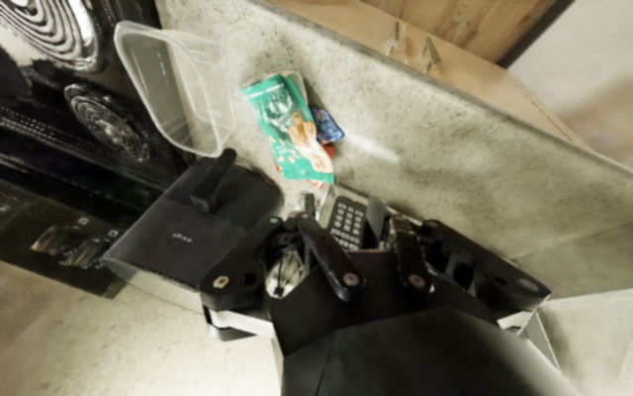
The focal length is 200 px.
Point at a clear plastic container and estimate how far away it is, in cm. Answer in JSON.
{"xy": [162, 68], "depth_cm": 33.3}
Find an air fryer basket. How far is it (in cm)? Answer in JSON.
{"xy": [228, 183], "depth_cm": 46.1}
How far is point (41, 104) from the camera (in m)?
0.468
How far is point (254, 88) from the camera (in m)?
0.295
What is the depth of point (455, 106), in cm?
28.6
